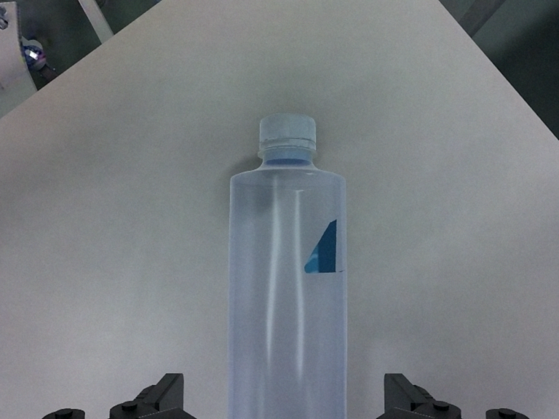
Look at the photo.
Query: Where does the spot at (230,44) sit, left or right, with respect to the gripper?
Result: Left, as far as I can tell.
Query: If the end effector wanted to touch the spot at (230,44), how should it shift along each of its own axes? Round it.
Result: Shift 1 in to the left, 8 in up and 3 in forward.
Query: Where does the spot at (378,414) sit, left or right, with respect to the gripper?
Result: Right, as far as I can tell.
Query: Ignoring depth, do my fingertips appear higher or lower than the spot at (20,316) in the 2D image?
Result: The fingertips are lower in the 2D image.
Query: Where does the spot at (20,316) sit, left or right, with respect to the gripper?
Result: Left, as far as I can tell.
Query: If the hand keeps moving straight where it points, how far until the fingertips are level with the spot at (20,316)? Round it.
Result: Something like 3 in.
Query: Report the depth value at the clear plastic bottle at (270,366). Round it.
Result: 8 in.
